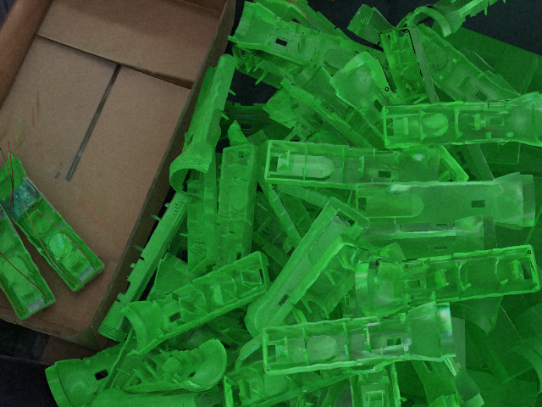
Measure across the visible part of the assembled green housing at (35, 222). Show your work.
True size ≈ 4.1 cm
Edge pixels: (23, 232), (54, 207)
Size in pixels = √((54 - 23)² + (232 - 207)²) = 40 px
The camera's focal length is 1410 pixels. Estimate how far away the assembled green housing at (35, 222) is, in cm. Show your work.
Distance from the camera = focal length · true size / size in pixels = 1410 · 4.1 / 40 = 144.5 cm
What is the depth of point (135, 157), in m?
1.51
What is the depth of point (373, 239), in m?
1.27
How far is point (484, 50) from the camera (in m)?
1.55
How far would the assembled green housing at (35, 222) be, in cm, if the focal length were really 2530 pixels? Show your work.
Distance from the camera = focal length · true size / size in pixels = 2530 · 4.1 / 40 = 259.3 cm
